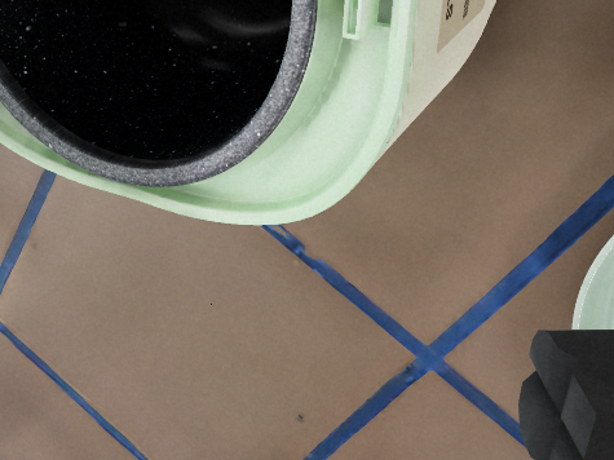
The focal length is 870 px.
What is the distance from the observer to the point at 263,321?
1.726 ft

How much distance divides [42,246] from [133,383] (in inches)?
4.53

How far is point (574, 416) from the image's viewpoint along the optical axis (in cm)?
10.4

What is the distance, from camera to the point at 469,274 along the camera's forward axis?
45.2 centimetres

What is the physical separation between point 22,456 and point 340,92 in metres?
0.564

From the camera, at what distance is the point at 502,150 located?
0.413 m

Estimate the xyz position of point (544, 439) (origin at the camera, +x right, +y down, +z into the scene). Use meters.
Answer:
(0.029, 0.026, 0.114)

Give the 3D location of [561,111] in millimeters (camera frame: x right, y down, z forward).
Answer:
(109, -52, 394)

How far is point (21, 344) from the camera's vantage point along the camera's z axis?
643 mm

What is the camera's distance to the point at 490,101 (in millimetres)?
405

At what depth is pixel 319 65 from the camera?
25.2cm

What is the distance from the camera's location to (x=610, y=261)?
0.392 m

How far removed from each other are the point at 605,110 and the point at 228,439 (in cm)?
33.0

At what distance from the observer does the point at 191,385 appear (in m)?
0.580

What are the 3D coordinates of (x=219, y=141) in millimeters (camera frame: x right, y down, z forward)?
(-29, -30, 289)

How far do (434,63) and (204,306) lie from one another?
30.2cm
